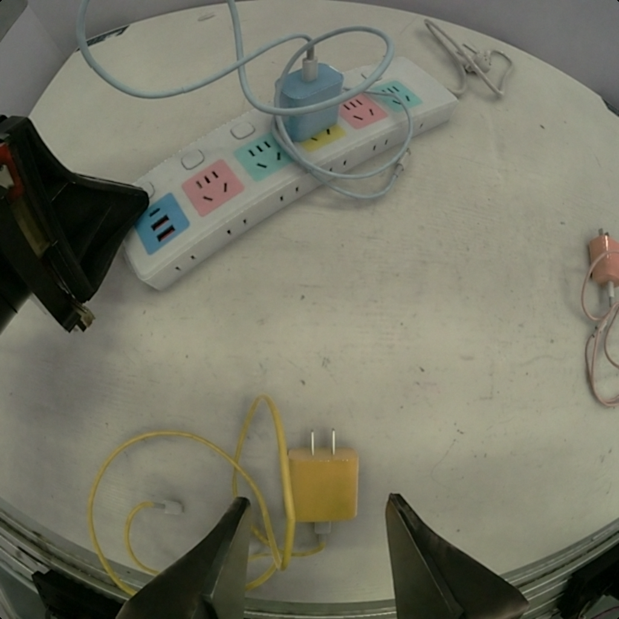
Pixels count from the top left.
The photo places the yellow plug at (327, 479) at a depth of 15 centimeters.
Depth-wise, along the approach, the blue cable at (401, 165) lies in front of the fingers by 10 centimeters.
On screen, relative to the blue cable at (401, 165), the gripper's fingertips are lower.
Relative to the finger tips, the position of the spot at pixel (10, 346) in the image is higher.
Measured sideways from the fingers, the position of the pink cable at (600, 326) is 26 centimeters right.
